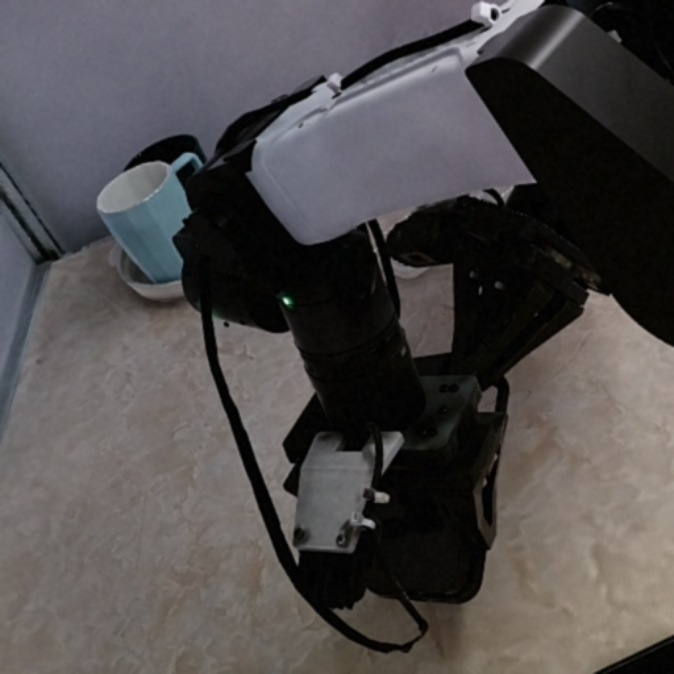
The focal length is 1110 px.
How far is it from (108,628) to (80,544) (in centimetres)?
10.5

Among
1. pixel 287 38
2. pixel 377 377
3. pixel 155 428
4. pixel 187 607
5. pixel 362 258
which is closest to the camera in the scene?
pixel 362 258

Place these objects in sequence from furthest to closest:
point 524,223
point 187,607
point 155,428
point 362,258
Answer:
point 155,428
point 187,607
point 524,223
point 362,258

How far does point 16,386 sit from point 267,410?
14.21 inches

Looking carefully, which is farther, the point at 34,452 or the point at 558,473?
the point at 34,452

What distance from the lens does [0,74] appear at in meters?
1.265

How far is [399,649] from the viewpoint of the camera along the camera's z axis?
0.569 meters

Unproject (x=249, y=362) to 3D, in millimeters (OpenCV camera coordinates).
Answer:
(-79, 23, 1008)

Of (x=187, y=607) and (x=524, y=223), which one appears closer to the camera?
(x=524, y=223)

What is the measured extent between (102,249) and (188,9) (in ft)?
0.949

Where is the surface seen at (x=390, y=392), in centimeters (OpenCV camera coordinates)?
(2.8, 3.0, 59.4)

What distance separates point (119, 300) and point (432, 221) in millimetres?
556

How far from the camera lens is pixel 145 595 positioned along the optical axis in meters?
0.837

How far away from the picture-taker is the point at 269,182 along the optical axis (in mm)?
490

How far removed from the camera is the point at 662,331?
0.366 m

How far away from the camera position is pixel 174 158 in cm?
122.0

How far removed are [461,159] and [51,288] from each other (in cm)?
94.0

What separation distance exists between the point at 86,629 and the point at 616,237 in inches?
24.14

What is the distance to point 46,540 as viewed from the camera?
933 mm

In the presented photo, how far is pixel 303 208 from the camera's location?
1.611 ft

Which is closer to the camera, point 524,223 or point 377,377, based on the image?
point 377,377

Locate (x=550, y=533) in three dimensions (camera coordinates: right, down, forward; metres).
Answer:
(0.140, 0.129, 0.729)

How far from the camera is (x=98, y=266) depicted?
1.266 m
